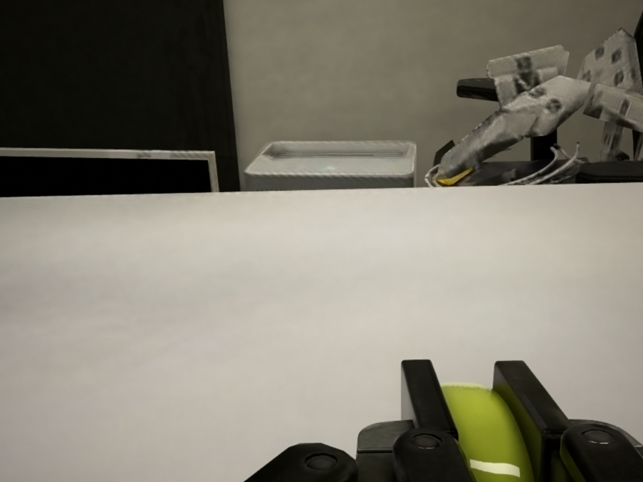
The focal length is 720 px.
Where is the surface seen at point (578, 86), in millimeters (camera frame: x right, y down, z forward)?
(409, -246, 1136)

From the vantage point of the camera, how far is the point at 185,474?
1.063ft

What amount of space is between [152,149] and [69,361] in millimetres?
1426

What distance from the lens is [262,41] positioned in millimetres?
1676

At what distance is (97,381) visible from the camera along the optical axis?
1.296 ft

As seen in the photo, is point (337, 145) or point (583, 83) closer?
point (583, 83)

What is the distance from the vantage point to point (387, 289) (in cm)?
47.9

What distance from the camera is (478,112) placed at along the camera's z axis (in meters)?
1.71

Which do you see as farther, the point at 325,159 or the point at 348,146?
the point at 348,146

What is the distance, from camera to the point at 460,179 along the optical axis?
4.257 feet

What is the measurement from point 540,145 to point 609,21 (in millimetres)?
433

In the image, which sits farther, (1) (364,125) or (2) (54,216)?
(1) (364,125)

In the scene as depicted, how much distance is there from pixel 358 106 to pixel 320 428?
1434 mm

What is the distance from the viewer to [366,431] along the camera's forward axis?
0.454ft

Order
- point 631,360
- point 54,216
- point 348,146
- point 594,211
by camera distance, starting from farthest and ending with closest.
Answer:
1. point 348,146
2. point 54,216
3. point 594,211
4. point 631,360

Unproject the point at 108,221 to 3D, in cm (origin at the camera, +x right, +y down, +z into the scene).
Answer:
(-18.2, -1.7, 61.7)

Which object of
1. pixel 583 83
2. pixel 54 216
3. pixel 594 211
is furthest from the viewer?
pixel 583 83

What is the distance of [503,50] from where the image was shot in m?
1.64

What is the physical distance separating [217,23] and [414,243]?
4.112 ft

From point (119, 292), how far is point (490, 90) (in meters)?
0.96

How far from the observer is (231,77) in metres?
1.71

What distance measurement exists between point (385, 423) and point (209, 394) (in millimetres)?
252

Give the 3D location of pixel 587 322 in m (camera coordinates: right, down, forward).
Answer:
(0.160, 0.049, 0.429)
